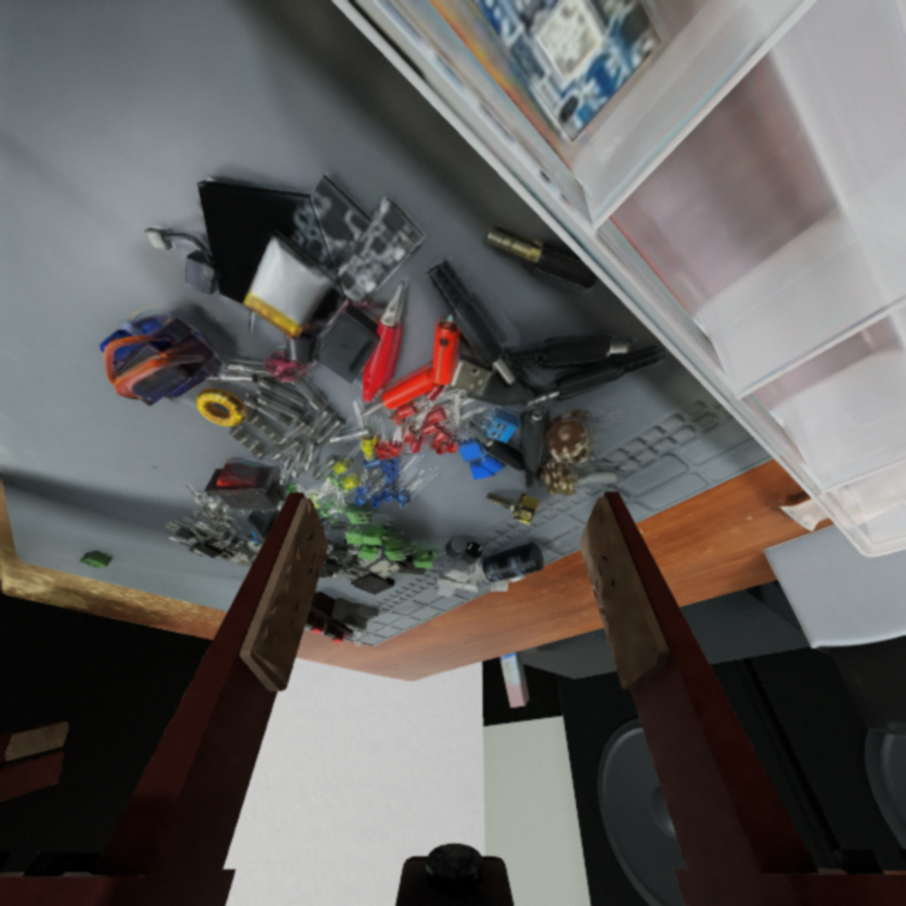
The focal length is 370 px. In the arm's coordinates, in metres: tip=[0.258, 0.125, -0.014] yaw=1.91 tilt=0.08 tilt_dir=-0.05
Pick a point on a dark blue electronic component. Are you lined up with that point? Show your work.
Dark blue electronic component: at (152, 368)
Going straight down, the gripper lands at: (458, 379)
Error right in the picture: about -0.105 m
Error up in the picture: about 0.018 m
Picture right, in the arm's axes = (cos(yaw), sin(yaw)) = (cos(1.91), sin(1.91)) = (-0.333, 0.943)
Picture up, in the arm's axes = (-sin(yaw), cos(yaw)) = (-0.943, -0.333)
Move = error right * picture right + error up * picture up = -0.105 * (-0.333, 0.943) + 0.018 * (-0.943, -0.333) = (0.018, -0.105) m
New position = tip + move = (0.258, 0.125) + (0.018, -0.105) = (0.276, 0.020) m
Distance to move = sqrt(0.018^2 + (-0.105)^2) = 0.107 m
Lined up (within 0.02 m)? 0.107 >= 0.02, so no
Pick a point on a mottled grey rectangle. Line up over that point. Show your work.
Mottled grey rectangle: at (398, 241)
Going straight down, the gripper lands at: (458, 379)
Error right in the picture: about -0.020 m
Error up in the picture: about 0.053 m
Picture right, in the arm's axes = (cos(yaw), sin(yaw)) = (cos(1.91), sin(1.91)) = (-0.333, 0.943)
Picture up, in the arm's axes = (-sin(yaw), cos(yaw)) = (-0.943, -0.333)
Move = error right * picture right + error up * picture up = -0.020 * (-0.333, 0.943) + 0.053 * (-0.943, -0.333) = (-0.043, -0.037) m
New position = tip + move = (0.258, 0.125) + (-0.043, -0.037) = (0.215, 0.088) m
Distance to move = sqrt((-0.043)^2 + (-0.037)^2) = 0.057 m
Already lined up (within 0.02 m)? 0.057 >= 0.02, so no
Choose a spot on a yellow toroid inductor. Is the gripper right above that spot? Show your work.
Yellow toroid inductor: at (208, 398)
Going straight down, the gripper lands at: (458, 379)
Error right in the picture: about -0.105 m
Error up in the picture: about -0.007 m
Picture right, in the arm's axes = (cos(yaw), sin(yaw)) = (cos(1.91), sin(1.91)) = (-0.333, 0.943)
Picture up, in the arm's axes = (-sin(yaw), cos(yaw)) = (-0.943, -0.333)
Move = error right * picture right + error up * picture up = -0.105 * (-0.333, 0.943) + (-0.007) * (-0.943, -0.333) = (0.042, -0.097) m
New position = tip + move = (0.258, 0.125) + (0.042, -0.097) = (0.300, 0.028) m
Distance to move = sqrt(0.042^2 + (-0.097)^2) = 0.106 m
Lined up (within 0.02 m)? 0.106 >= 0.02, so no
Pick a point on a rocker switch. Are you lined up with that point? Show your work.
Rocker switch: at (258, 489)
Going straight down, the gripper lands at: (458, 379)
Error right in the picture: about -0.101 m
Error up in the picture: about -0.059 m
Picture right, in the arm's axes = (cos(yaw), sin(yaw)) = (cos(1.91), sin(1.91)) = (-0.333, 0.943)
Picture up, in the arm's axes = (-sin(yaw), cos(yaw)) = (-0.943, -0.333)
Move = error right * picture right + error up * picture up = -0.101 * (-0.333, 0.943) + (-0.059) * (-0.943, -0.333) = (0.089, -0.076) m
New position = tip + move = (0.258, 0.125) + (0.089, -0.076) = (0.347, 0.049) m
Distance to move = sqrt(0.089^2 + (-0.076)^2) = 0.117 m
Lined up (within 0.02 m)? 0.117 >= 0.02, so no
